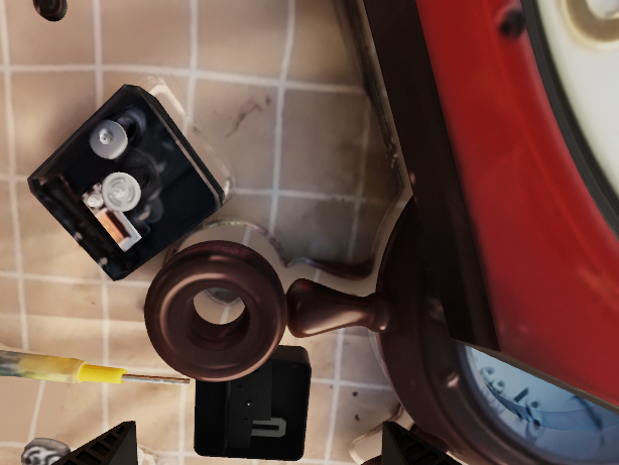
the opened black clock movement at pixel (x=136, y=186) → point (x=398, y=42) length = 10.7 cm.
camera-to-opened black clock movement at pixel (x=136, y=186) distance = 13.7 cm.
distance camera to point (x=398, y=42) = 9.9 cm.
